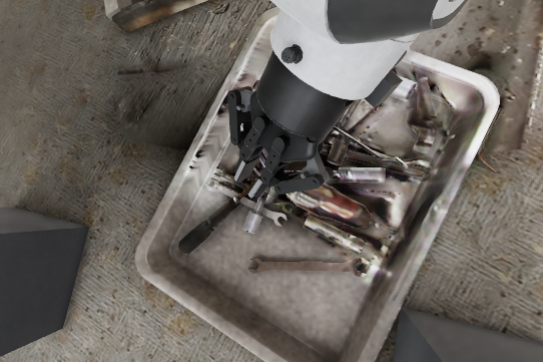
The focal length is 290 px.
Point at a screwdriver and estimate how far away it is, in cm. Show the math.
Pixel: (341, 210)
Edges: (336, 221), (348, 197)
Span in the image = √((348 - 336)² + (221 - 197)²) = 27 px
True span ≈ 3.0 cm
Depth = focal length · true span / span in the image = 290 · 3.0 / 27 = 32.2 cm
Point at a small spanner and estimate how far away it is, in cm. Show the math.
Pixel: (332, 267)
Edges: (258, 266), (355, 266)
Span in the image = 355 - 258 = 97 px
True span ≈ 11.5 cm
Depth = focal length · true span / span in the image = 290 · 11.5 / 97 = 34.4 cm
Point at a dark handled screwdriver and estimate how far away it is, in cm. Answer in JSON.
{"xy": [188, 244], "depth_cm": 35.9}
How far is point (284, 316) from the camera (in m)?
0.35
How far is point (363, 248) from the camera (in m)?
0.33
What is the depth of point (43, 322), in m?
0.37
